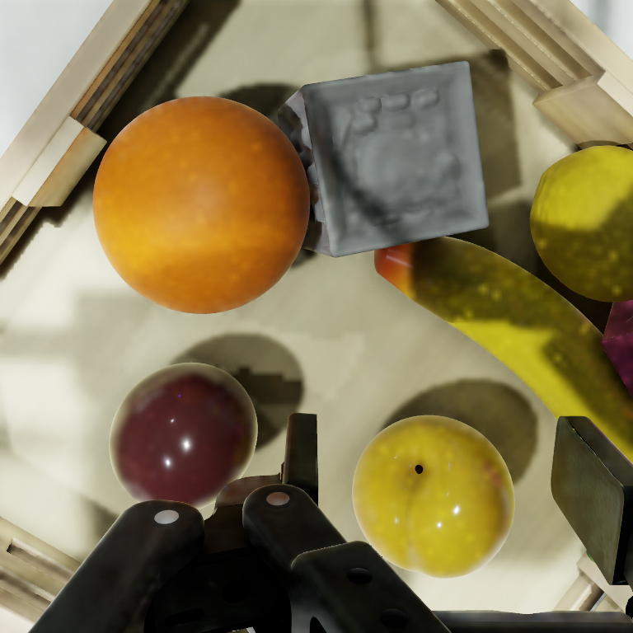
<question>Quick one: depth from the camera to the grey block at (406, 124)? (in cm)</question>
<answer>about 21.9 centimeters</answer>
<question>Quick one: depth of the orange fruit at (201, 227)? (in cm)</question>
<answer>about 19.8 centimeters</answer>
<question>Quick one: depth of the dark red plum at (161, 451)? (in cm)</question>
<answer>about 22.5 centimeters</answer>
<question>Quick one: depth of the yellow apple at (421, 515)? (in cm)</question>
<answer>about 23.7 centimeters</answer>
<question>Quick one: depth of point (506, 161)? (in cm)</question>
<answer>about 28.0 centimeters</answer>
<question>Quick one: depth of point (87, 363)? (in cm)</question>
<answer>about 26.7 centimeters</answer>
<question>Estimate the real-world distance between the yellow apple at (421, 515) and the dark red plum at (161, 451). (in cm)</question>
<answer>about 9.2 centimeters</answer>
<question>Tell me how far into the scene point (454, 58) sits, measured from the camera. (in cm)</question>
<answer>about 27.0 centimeters</answer>
